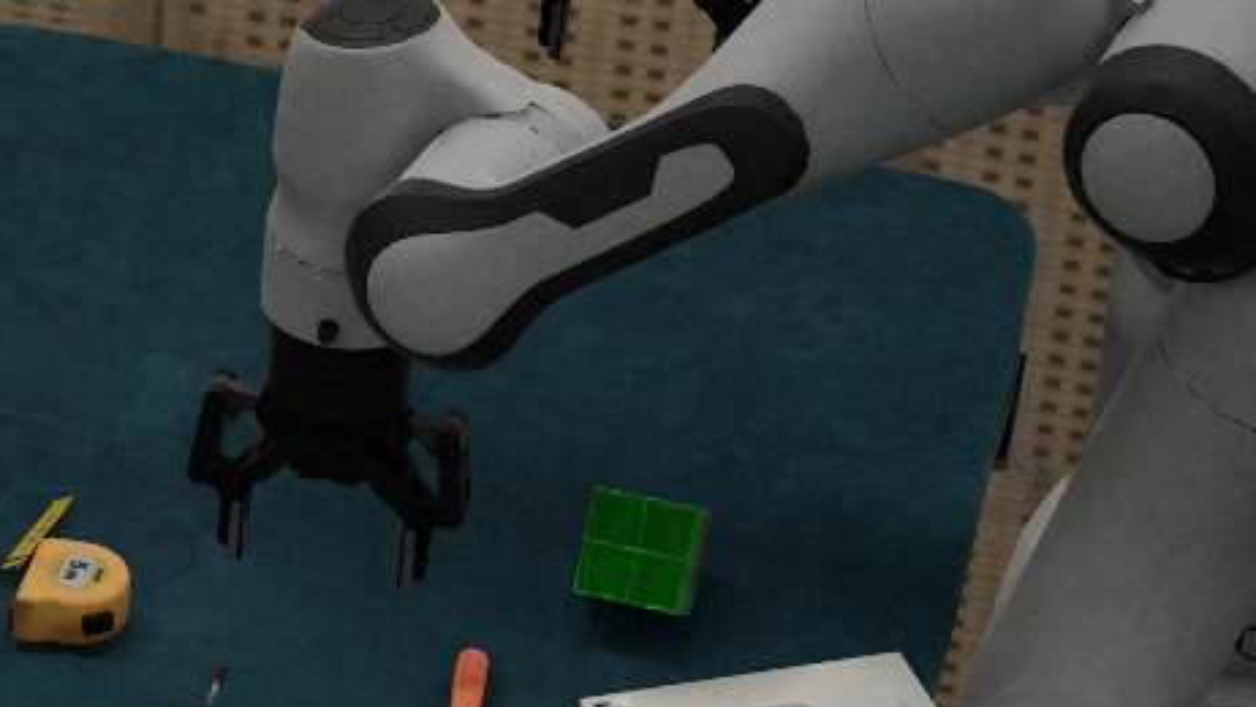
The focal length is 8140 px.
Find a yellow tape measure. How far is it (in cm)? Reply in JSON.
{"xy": [91, 602], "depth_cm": 458.1}
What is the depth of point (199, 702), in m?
4.566
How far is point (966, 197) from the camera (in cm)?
503.1
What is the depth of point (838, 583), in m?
4.694
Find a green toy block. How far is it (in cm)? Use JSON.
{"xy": [634, 566], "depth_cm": 461.2}
